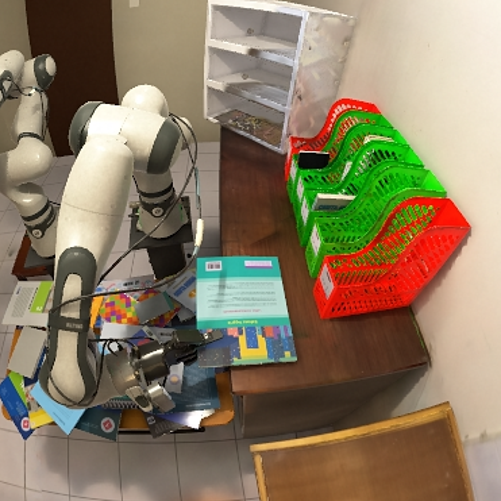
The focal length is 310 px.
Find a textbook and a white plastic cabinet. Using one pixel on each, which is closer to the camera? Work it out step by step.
Textbook: at (231, 299), depth ~ 65.3 cm
White plastic cabinet: at (292, 91), depth ~ 88.0 cm
Compare the depths: 65.3 < 88.0
Closer: textbook
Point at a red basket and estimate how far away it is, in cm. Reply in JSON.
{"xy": [367, 107], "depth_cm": 85.4}
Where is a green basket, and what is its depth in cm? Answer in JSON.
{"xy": [296, 172], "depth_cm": 83.3}
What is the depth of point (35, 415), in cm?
53.9
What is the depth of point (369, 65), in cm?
84.3
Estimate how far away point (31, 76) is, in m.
0.546
